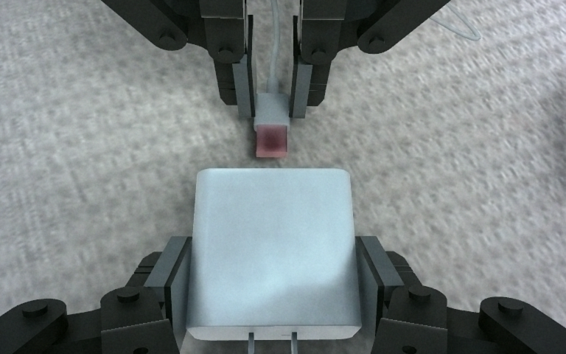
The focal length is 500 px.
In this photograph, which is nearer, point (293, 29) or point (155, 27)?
point (155, 27)

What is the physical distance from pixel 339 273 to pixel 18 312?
8.1 cm

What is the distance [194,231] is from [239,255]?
1.6 centimetres

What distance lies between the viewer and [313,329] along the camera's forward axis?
14.0 centimetres

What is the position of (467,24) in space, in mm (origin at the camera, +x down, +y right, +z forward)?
(-74, 90, 242)

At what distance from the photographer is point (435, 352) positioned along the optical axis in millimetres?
83

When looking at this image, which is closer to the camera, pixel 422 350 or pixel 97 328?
pixel 422 350

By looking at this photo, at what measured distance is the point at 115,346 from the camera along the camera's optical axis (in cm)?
8.4

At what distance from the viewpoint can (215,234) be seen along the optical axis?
14.6 centimetres

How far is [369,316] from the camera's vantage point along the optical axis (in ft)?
0.425

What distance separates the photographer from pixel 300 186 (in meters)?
0.153

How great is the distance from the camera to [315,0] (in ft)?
0.444

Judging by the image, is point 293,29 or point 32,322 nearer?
point 32,322

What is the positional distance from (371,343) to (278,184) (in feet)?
0.177

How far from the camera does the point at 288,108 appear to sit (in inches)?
7.92

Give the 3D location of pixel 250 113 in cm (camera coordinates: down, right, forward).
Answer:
(-2.5, -1.3, 19.7)

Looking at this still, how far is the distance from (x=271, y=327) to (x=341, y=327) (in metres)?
0.019
